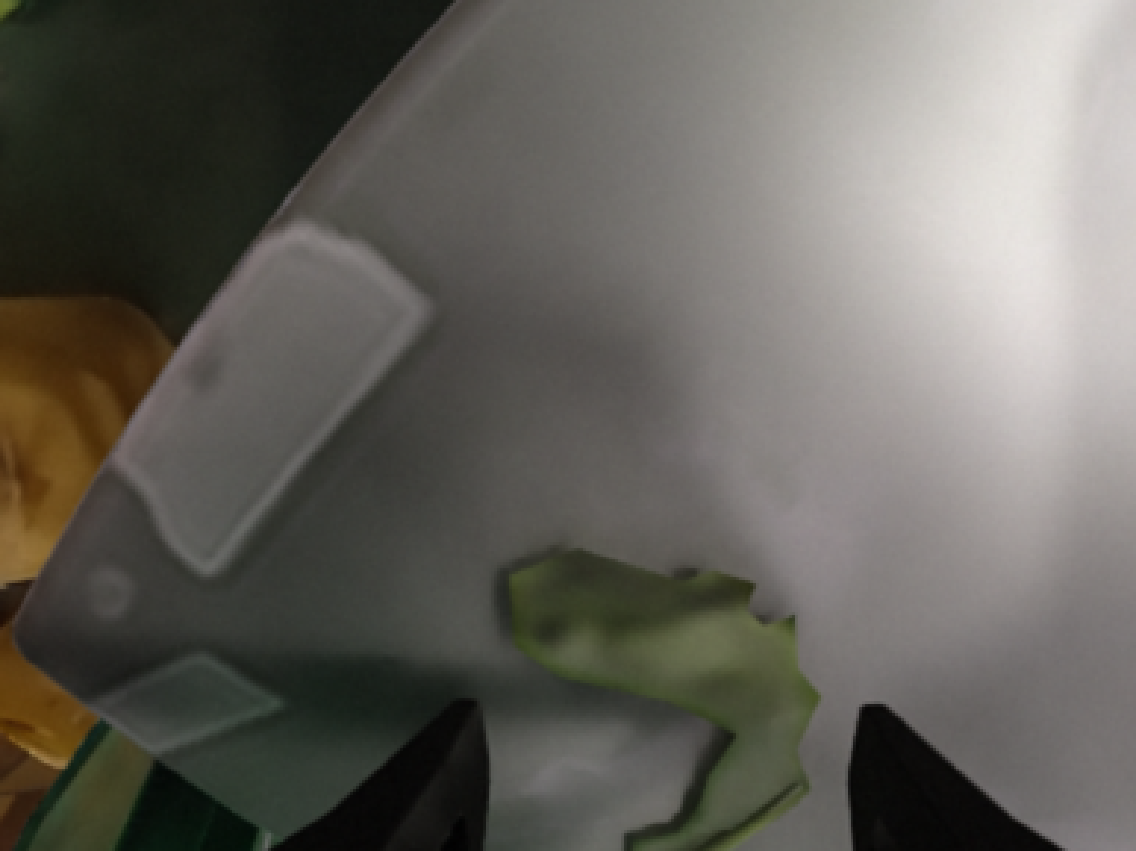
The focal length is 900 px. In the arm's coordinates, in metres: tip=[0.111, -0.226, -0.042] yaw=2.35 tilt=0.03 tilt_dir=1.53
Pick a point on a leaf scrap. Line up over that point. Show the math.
Leaf scrap: at (701, 616)
Spot straight below the gripper: (668, 682)
Gap right in the image: about 0.005 m
Gap up in the image: about 0.012 m
Image right, in the arm's axes = (cos(yaw), sin(yaw)) = (cos(2.35), sin(2.35)) = (-0.703, 0.711)
Image up, in the arm's axes = (-sin(yaw), cos(yaw)) = (-0.711, -0.703)
Move = gap right * image right + gap up * image up = 0.005 * (-0.703, 0.711) + 0.012 * (-0.711, -0.703) = (-0.012, -0.005) m
New position = tip + move = (0.111, -0.226) + (-0.012, -0.005) = (0.099, -0.231) m
Length of the move = sqrt((-0.012)^2 + (-0.005)^2) = 0.013 m
Lined up to begin with (within 0.02 m)? 0.013 < 0.02, so yes
